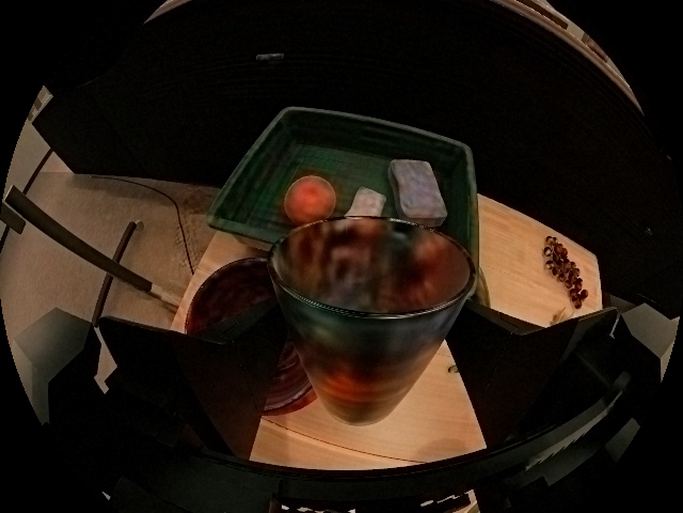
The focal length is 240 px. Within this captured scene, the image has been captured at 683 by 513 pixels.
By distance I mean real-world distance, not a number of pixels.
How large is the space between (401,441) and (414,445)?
0.061ft

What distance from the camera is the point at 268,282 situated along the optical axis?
9.85 inches

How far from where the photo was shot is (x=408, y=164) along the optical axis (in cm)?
35.0

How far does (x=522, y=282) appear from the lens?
0.309m

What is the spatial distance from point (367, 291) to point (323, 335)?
0.073 metres

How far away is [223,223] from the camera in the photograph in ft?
0.827

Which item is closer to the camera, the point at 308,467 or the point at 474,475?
the point at 474,475

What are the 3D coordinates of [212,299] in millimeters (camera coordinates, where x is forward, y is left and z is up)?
(220, 134, -45)

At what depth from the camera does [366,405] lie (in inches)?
3.32

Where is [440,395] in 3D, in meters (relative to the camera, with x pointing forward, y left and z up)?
(0.247, -0.126, -0.177)

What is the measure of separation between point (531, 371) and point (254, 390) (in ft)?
0.275

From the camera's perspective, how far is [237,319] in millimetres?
71

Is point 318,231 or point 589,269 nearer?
point 318,231

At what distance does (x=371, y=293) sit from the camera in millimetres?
131

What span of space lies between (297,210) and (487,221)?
1.028 feet

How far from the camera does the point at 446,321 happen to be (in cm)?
6.0

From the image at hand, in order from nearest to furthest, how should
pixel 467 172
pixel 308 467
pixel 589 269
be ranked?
pixel 308 467 → pixel 467 172 → pixel 589 269
